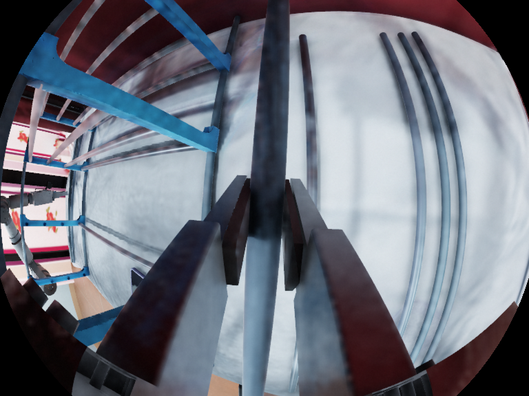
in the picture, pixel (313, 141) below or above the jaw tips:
Above.
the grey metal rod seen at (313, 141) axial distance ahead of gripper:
142 millimetres.
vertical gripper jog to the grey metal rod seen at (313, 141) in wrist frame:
5 millimetres up.
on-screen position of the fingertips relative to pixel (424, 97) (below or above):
Below.
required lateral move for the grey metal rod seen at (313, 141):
Right.
